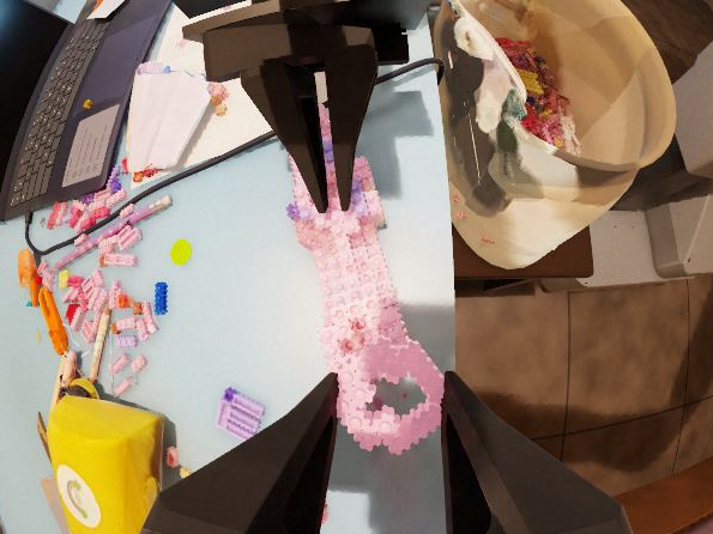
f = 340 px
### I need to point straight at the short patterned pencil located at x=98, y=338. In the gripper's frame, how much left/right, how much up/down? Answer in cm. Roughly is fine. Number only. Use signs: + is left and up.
(+24, -5)

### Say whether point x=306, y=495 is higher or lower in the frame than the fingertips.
lower

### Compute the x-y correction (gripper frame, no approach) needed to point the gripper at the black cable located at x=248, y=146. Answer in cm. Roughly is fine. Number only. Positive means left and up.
(+10, +7)

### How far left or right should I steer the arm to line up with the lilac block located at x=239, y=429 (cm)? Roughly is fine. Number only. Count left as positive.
+10

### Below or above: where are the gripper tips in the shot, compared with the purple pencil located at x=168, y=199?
below

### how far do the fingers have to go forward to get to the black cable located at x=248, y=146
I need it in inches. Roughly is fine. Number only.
6

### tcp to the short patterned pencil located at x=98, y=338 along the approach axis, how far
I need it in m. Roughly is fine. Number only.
0.07

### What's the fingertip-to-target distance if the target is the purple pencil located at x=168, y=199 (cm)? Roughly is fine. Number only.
22

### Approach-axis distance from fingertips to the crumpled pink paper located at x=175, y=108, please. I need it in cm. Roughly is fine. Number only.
16

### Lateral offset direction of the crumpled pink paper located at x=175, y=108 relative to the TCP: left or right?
left

